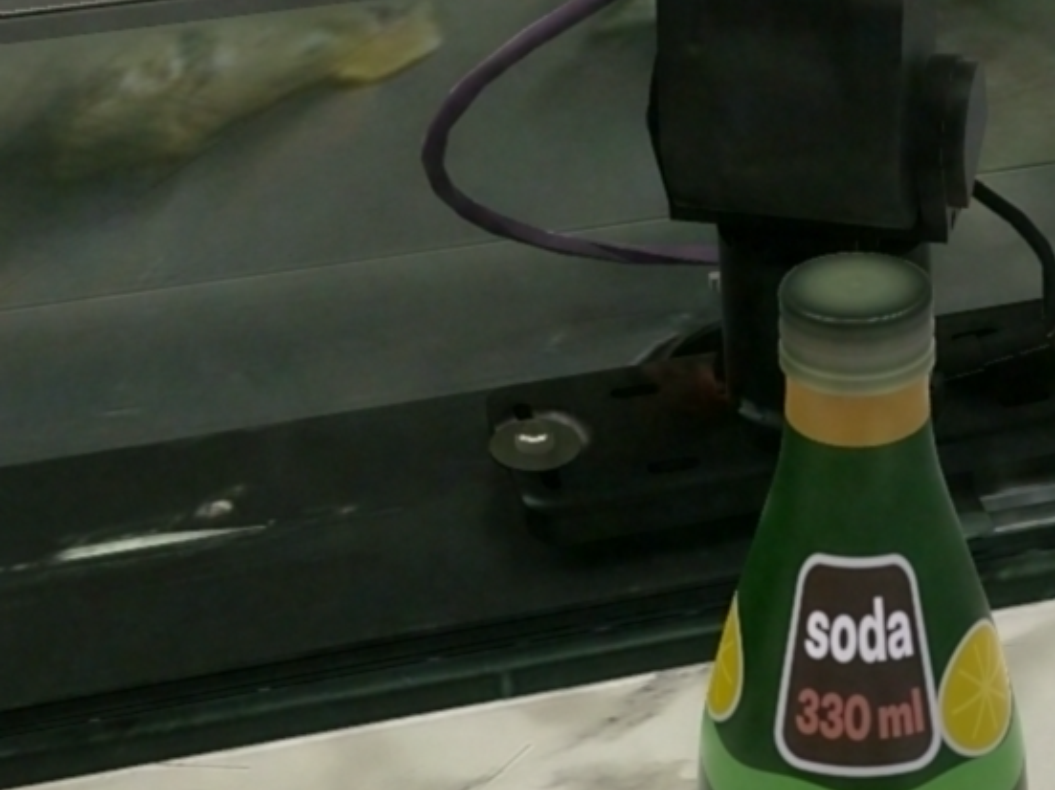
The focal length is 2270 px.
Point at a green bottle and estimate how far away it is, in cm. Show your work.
Position in the image: (864, 643)
Edge pixels: (699, 748), (1024, 748)
Span in the image = 1024 - 699 = 325 px
Actual span ≈ 6.4 cm
Depth = focal length * actual span / span in the image = 2270 * 6.4 / 325 = 44.7 cm
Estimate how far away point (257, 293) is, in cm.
82.0
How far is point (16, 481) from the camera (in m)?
0.711
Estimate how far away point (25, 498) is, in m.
0.702
